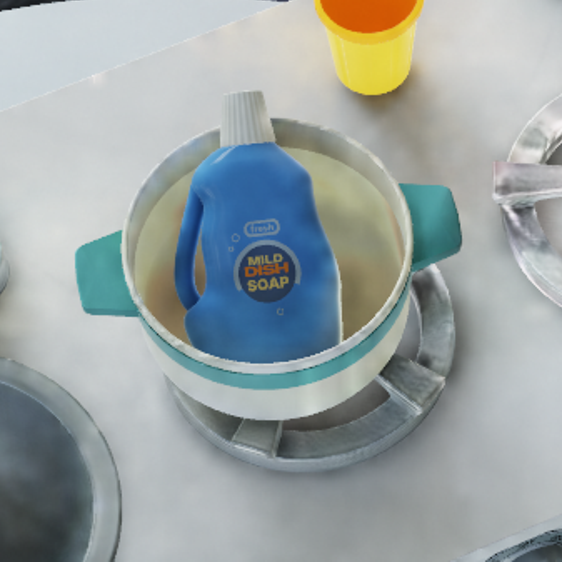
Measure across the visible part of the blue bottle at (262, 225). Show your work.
Actual size ≈ 6.2 cm
Edge pixels: (176, 246), (318, 213)
Size in pixels = √((318 - 176)² + (246 - 213)²) = 146 px
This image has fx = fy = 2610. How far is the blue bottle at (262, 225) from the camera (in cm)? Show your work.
Distance = focal length × actual size / size in pixels = 2610 × 6.2 / 146 = 110.8 cm
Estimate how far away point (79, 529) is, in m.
1.17
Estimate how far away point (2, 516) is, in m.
1.20
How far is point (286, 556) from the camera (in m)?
1.12
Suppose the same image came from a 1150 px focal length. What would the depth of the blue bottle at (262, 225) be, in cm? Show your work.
Distance = focal length × actual size / size in pixels = 1150 × 6.2 / 146 = 48.8 cm
